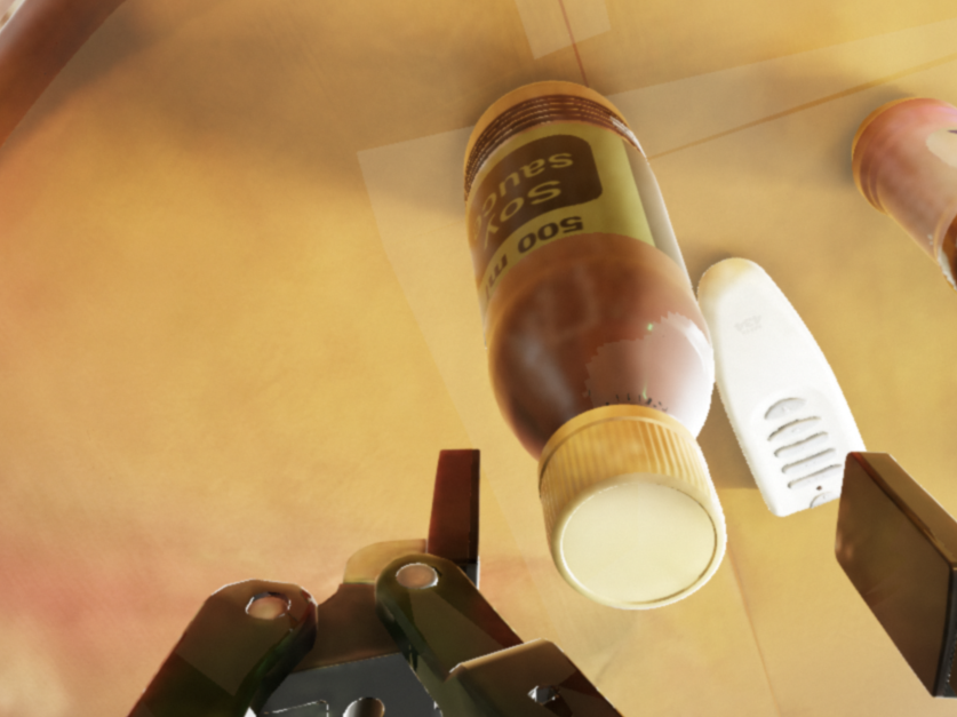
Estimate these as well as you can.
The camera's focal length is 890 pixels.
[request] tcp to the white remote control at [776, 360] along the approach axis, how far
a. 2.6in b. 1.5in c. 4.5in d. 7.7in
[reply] d
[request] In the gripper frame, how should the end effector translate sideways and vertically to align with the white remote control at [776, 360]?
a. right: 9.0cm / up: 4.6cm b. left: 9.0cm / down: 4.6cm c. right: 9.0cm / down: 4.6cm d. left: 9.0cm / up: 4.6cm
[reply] c
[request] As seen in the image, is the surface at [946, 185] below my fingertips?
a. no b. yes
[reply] a
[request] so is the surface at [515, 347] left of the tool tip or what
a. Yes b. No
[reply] a
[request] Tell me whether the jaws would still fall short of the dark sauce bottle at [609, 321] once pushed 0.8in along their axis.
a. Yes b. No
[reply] a
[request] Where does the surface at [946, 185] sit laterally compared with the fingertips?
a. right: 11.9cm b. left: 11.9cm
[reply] a
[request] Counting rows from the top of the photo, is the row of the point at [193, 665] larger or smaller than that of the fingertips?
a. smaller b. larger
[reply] b
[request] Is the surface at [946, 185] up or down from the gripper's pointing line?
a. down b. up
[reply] b
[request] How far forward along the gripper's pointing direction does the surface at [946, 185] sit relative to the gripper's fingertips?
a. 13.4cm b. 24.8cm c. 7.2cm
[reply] a
